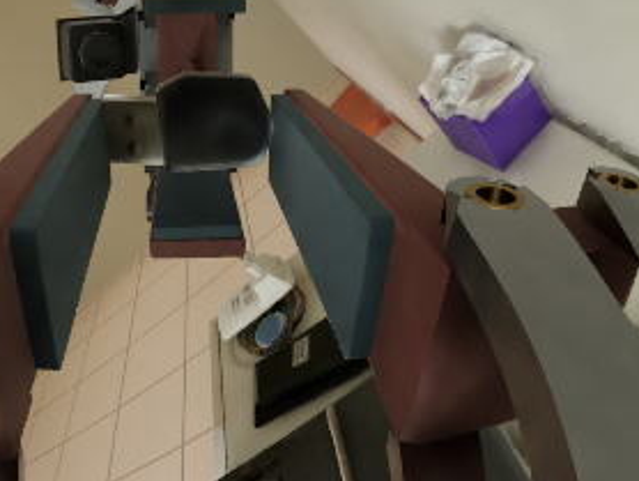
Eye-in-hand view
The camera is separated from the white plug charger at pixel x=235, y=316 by 61.2 cm.
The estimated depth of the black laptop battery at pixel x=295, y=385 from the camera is 49.9 cm.
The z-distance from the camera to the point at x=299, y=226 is 8.6 cm.
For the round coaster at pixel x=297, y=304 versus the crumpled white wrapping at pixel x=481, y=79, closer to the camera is the crumpled white wrapping.
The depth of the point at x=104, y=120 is 9.3 cm.
